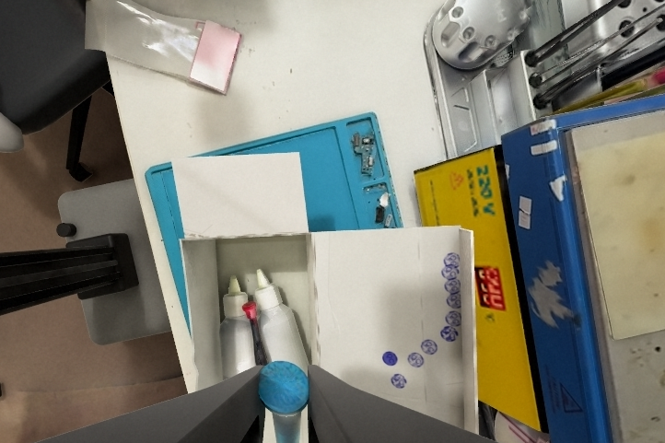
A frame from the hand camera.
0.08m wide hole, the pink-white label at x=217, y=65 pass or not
Yes.

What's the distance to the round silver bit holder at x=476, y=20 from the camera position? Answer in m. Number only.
0.261

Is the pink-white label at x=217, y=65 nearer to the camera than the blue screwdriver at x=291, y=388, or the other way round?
blue screwdriver

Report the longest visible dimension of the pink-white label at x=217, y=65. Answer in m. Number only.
0.057

